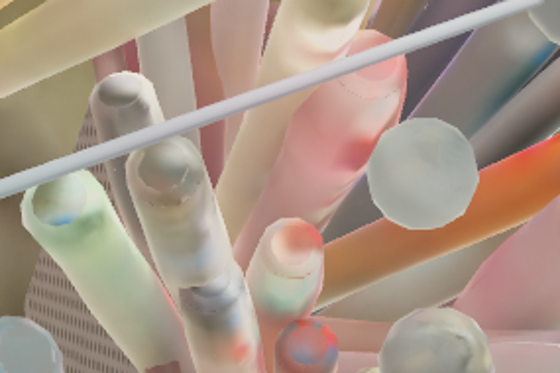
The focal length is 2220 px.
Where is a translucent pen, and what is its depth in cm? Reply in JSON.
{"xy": [177, 183], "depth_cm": 27.8}
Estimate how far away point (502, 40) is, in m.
0.363
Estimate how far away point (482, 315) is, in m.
0.345
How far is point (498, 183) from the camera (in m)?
0.345
